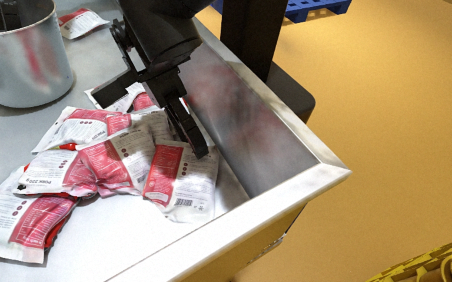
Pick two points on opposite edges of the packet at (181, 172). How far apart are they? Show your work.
Actual size ≈ 17.1 cm
Edge pixels: (176, 223), (185, 142)
Apparent size = √((185 − 176)² + (223 − 142)²) = 81 px
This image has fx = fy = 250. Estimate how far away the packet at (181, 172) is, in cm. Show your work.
Depth = focal length × actual size ÷ apparent size = 250 × 17.1 ÷ 81 = 52.8 cm
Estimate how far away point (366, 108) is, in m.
1.564
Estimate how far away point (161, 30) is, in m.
0.295
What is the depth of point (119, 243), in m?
0.428
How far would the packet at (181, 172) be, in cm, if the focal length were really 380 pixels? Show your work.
Depth = focal length × actual size ÷ apparent size = 380 × 17.1 ÷ 81 = 80.2 cm
